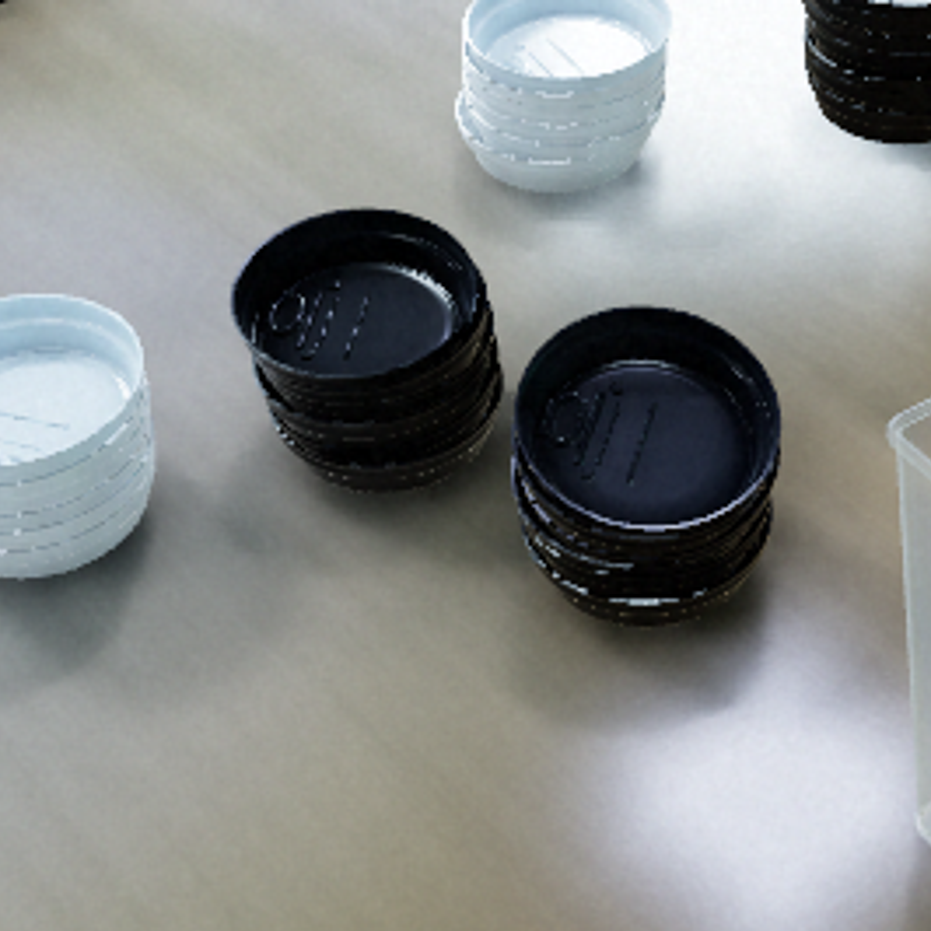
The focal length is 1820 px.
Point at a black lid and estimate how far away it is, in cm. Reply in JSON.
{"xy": [673, 386], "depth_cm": 58.7}
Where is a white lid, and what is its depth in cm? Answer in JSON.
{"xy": [68, 386], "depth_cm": 59.9}
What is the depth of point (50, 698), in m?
0.572
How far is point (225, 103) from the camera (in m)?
0.785
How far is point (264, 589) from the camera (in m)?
0.600
